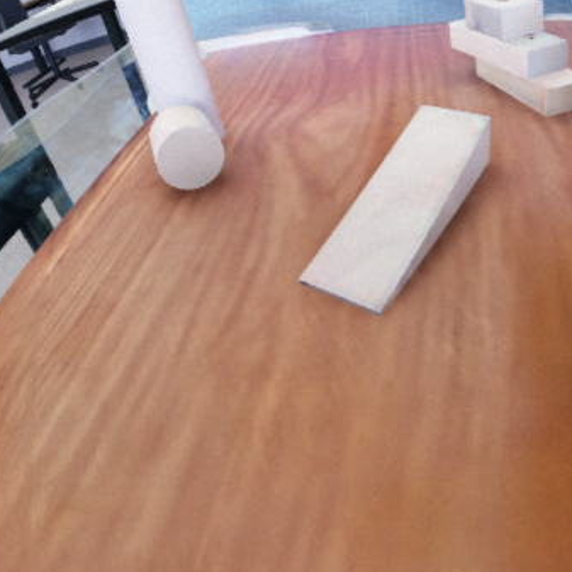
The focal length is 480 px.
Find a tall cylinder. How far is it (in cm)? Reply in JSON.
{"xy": [163, 24], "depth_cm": 19.9}
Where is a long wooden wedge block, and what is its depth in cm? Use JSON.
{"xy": [384, 255], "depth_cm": 13.9}
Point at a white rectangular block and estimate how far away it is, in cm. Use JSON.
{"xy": [547, 51], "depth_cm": 17.3}
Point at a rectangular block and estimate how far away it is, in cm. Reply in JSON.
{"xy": [545, 99], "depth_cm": 17.5}
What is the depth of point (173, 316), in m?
0.154
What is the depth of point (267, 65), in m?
0.318
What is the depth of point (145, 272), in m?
0.176
